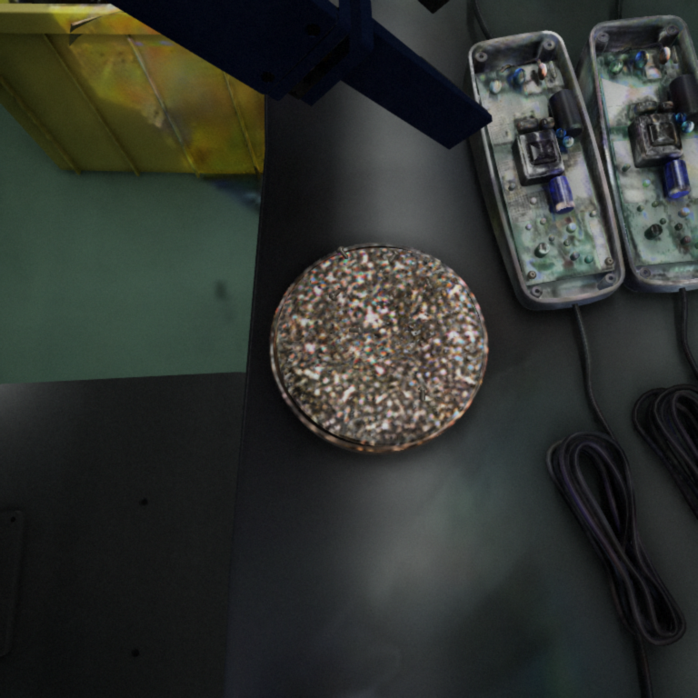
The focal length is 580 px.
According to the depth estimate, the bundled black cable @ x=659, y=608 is 32 centimeters from the camera.
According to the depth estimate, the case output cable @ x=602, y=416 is 36 centimeters from the camera.
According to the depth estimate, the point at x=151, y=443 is 78 centimeters from the camera.
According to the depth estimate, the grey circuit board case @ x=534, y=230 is 38 centimeters from the camera.
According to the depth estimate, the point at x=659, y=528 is 35 centimeters from the camera.
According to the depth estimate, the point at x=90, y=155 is 128 centimeters from the camera.
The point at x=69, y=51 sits 98 centimeters from the camera.
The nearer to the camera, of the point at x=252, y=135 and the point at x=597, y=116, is the point at x=597, y=116.
